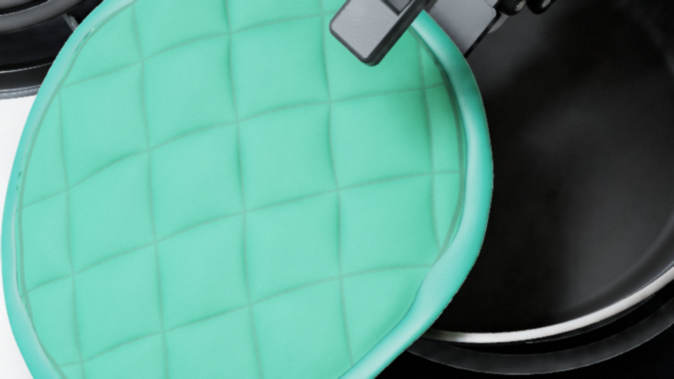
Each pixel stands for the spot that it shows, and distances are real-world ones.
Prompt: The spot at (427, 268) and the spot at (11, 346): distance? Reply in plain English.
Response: Somewhere around 17.0 centimeters.

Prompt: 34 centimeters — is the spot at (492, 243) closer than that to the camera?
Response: no

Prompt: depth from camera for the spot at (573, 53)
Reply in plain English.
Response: Roughly 69.5 centimeters.

